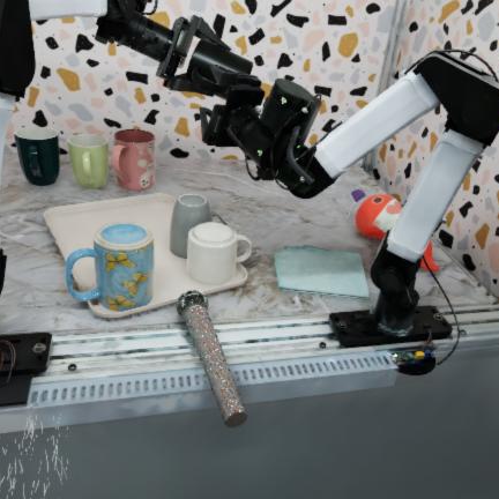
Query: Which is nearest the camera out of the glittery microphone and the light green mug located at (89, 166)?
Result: the glittery microphone
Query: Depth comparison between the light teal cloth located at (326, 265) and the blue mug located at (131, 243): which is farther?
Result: the light teal cloth
